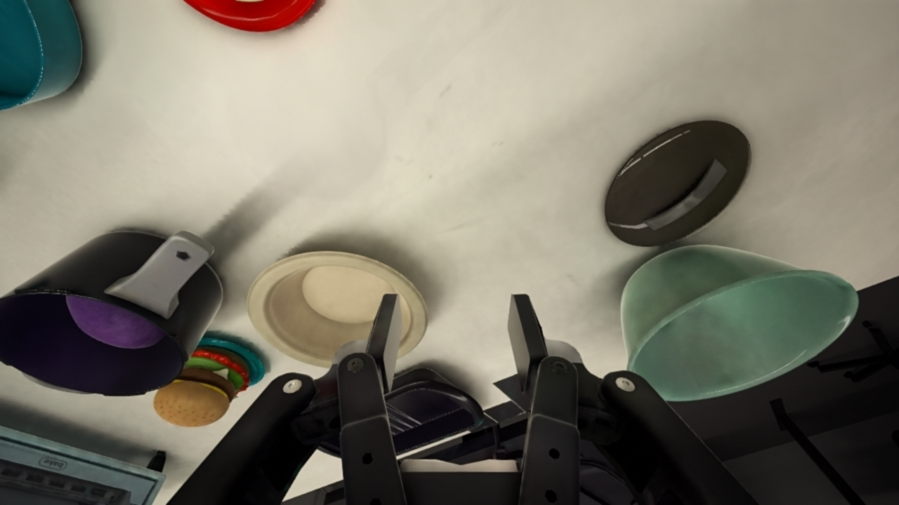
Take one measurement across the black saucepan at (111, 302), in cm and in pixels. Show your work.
True span ≈ 13.3 cm
Opposite edges: (111, 232), (111, 396)
Span in the image = 396 - 232 = 164 px
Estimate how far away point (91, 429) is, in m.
0.458
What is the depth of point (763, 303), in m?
0.299
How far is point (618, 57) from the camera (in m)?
0.207
